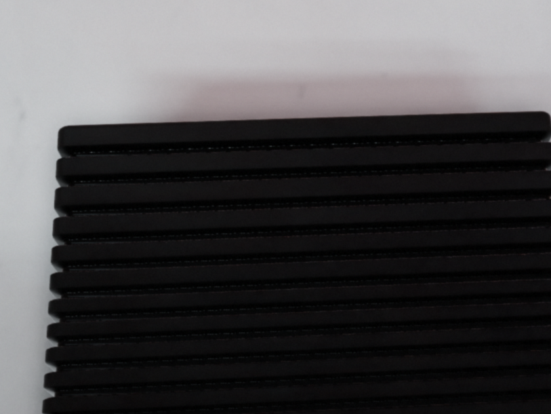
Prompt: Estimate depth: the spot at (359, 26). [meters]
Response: 0.155 metres

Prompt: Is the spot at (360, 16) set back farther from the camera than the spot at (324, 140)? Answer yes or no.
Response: yes

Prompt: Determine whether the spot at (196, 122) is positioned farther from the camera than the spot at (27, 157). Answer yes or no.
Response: no

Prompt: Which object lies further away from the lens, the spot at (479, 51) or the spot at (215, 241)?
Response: the spot at (479, 51)

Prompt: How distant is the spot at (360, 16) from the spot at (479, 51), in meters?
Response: 0.022 metres

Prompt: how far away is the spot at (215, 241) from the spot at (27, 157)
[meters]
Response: 0.051 metres

